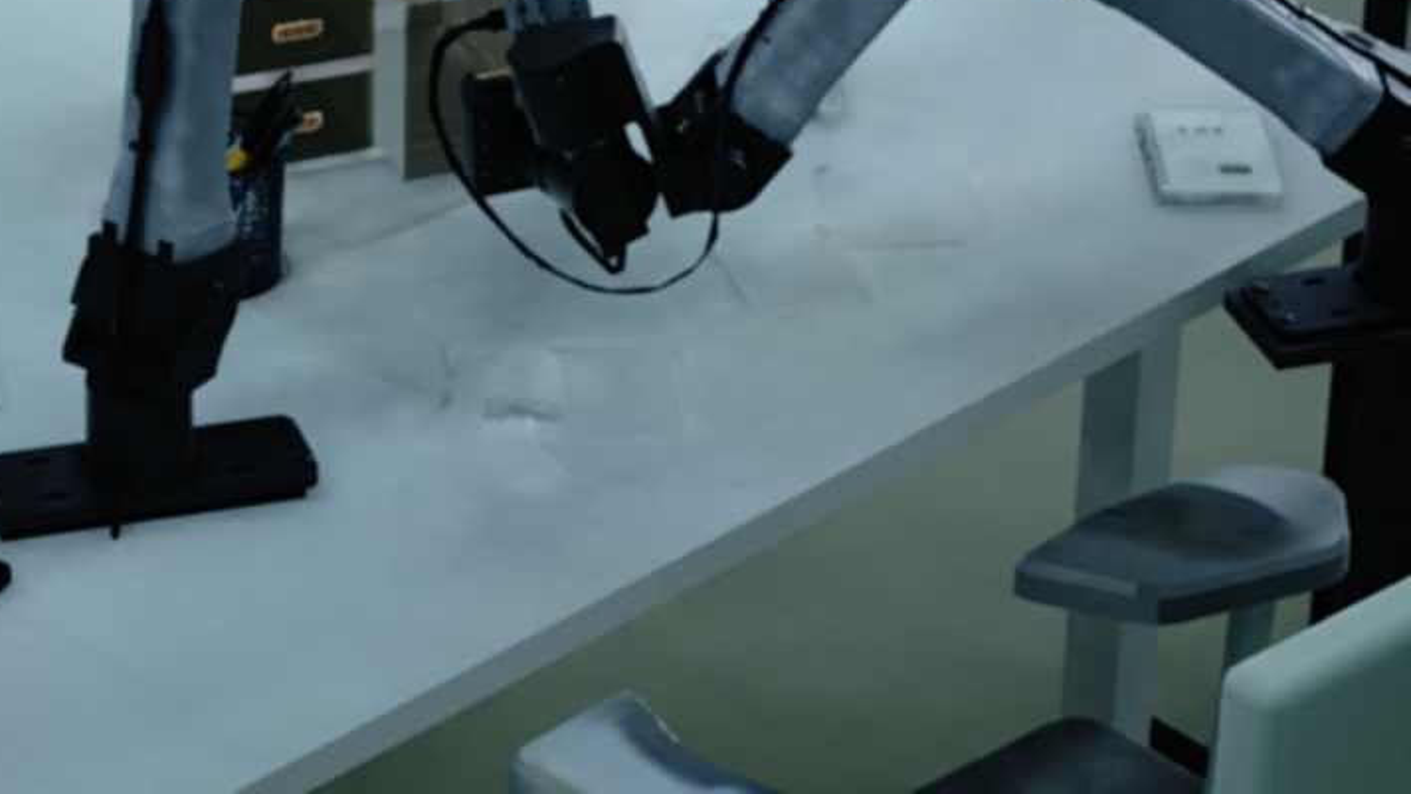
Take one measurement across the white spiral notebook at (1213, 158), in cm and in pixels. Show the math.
True span ≈ 8.2 cm
Edges: (1143, 158), (1271, 158)
Span in pixels = 1271 - 1143 = 128 px
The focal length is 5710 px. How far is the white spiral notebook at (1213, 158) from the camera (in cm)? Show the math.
Distance from the camera = focal length * true span / span in pixels = 5710 * 8.2 / 128 = 365.8 cm
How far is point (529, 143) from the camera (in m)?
3.486
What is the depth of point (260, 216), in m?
3.487
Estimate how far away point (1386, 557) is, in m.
3.561
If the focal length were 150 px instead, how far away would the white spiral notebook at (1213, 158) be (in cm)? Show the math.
Distance from the camera = focal length * true span / span in pixels = 150 * 8.2 / 128 = 9.6 cm
